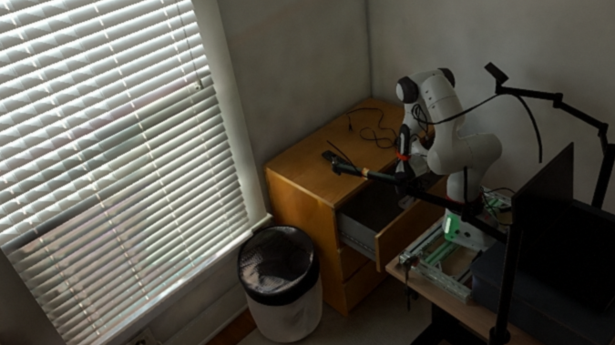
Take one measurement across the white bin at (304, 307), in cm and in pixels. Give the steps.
Physical size ≈ 36.6 cm
Edge pixels: (255, 322), (321, 285)
Size in pixels = √((321 − 255)² + (322 − 285)²) = 76 px
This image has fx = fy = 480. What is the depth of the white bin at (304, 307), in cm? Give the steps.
Depth = focal length × physical size / size in pixels = 480 × 36.6 / 76 = 231.2 cm
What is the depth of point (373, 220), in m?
2.213
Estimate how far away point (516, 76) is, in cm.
206.5
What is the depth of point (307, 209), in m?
2.186
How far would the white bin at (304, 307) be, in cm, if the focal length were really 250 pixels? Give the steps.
Depth = focal length × physical size / size in pixels = 250 × 36.6 / 76 = 120.4 cm
